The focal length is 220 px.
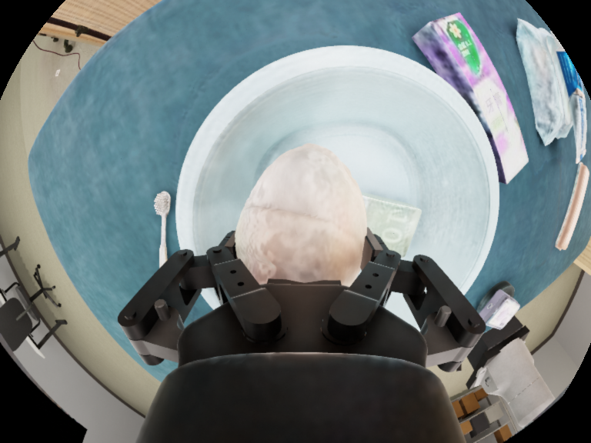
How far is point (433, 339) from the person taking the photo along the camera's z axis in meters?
0.061

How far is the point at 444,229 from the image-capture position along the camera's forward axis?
18.3 cm

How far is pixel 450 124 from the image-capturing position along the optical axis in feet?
0.389

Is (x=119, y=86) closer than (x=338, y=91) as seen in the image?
No

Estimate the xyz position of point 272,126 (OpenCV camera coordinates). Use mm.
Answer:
(-18, -73, 158)

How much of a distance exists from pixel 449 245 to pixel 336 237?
0.150 metres

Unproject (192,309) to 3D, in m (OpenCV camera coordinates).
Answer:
(-0.151, 0.130, 0.282)

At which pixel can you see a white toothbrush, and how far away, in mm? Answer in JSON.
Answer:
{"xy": [161, 200], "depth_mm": 209}

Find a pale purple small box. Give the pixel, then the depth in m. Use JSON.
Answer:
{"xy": [501, 309], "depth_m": 0.225}

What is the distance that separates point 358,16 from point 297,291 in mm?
249

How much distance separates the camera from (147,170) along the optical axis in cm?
21.0

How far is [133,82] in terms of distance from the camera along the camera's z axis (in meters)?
0.171

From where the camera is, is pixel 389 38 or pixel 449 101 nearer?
pixel 449 101

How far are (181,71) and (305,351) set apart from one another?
25.7cm

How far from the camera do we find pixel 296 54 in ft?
0.326

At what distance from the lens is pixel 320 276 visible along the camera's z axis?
0.336 ft

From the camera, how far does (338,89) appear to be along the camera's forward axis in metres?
0.128

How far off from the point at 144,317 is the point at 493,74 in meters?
0.318

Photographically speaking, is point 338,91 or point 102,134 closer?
point 338,91
